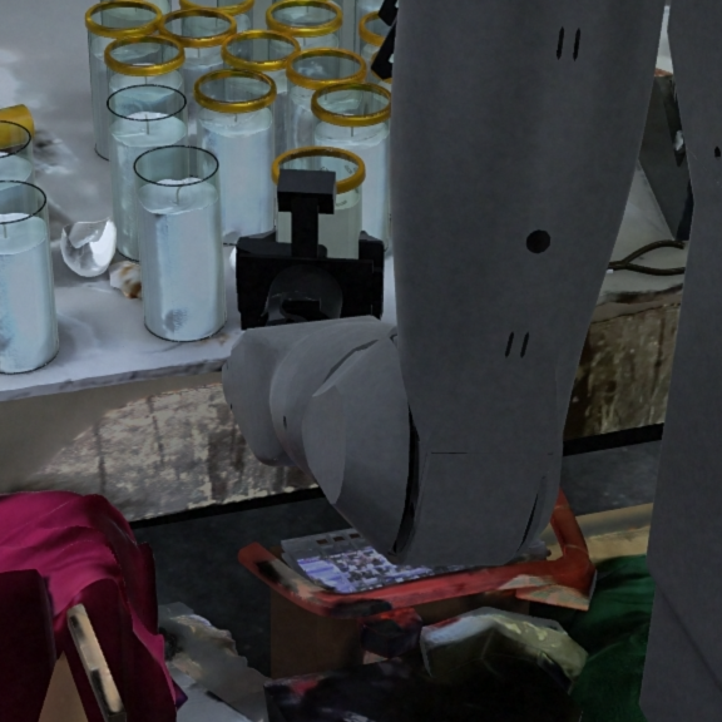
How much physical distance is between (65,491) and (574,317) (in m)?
0.677

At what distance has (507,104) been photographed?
0.773 metres

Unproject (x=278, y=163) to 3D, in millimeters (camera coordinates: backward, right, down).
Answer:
(-1510, -66, -158)

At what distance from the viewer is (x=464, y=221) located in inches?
31.39

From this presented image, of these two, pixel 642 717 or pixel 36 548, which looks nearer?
pixel 36 548

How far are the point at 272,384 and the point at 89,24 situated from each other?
717 millimetres

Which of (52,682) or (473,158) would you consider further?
(52,682)

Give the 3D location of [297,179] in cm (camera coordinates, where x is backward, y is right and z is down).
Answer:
(-140.1, -4.7, -13.5)

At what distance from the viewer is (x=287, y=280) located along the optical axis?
1422mm

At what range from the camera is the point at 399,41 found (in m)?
0.808

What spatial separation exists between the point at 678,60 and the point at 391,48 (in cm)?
43.9

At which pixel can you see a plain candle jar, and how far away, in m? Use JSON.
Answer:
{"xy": [4, 212], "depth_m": 1.526}

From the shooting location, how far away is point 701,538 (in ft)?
3.607

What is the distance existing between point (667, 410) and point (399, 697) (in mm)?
988

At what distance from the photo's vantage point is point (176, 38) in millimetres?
1739

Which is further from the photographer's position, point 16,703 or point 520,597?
point 520,597

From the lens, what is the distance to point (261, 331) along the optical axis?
121.5cm

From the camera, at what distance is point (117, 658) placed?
4.614 ft
